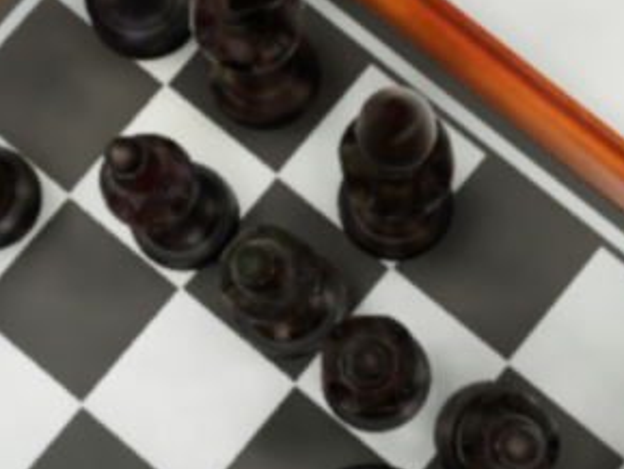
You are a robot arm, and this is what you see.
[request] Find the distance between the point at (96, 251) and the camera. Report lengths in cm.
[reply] 26.9 centimeters or so.
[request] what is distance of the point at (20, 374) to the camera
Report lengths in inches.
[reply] Around 10.4 inches.
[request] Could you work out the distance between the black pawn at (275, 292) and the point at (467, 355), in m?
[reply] approx 0.069 meters
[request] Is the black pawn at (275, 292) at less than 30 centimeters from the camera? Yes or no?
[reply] Yes
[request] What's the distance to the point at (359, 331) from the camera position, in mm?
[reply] Depth: 210 millimeters.
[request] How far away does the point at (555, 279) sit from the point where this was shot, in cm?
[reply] It's about 25.9 centimeters away.
